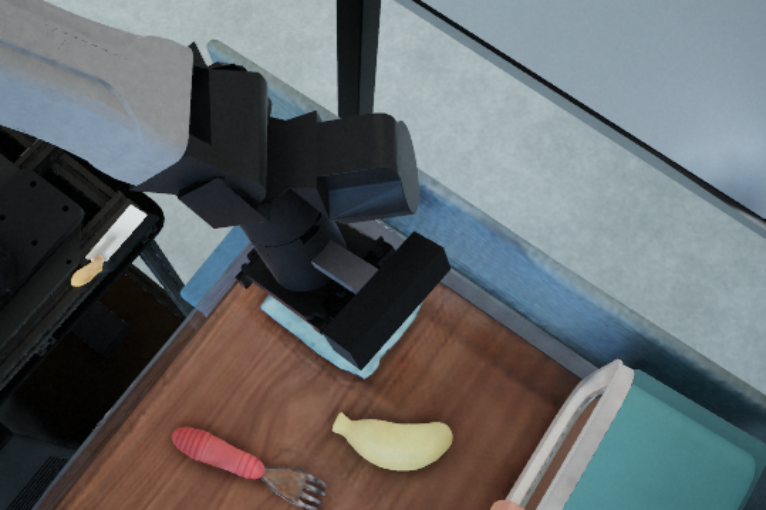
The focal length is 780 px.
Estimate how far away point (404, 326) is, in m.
0.66
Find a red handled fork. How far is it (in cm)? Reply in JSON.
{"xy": [243, 462], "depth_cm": 62.3}
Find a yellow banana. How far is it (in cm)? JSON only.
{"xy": [422, 438], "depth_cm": 61.2}
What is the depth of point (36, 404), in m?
1.18
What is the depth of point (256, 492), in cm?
62.9
